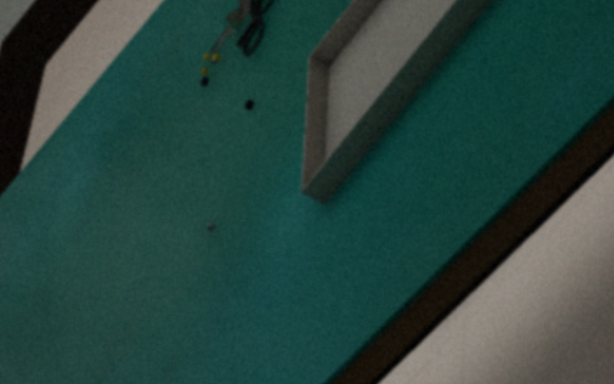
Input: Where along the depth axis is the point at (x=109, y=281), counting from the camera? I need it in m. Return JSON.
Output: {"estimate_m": 3.55}
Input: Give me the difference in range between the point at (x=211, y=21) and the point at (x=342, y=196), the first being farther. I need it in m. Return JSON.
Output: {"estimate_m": 0.60}
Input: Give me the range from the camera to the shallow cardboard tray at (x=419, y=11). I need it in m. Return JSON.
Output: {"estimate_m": 3.08}
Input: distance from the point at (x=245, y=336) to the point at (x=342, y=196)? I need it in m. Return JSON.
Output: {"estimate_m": 0.16}
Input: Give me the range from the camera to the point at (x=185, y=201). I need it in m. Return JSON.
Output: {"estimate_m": 3.44}
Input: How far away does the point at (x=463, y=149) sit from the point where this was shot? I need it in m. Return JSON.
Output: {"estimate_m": 2.84}
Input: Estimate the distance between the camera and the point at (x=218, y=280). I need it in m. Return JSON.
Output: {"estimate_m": 3.24}
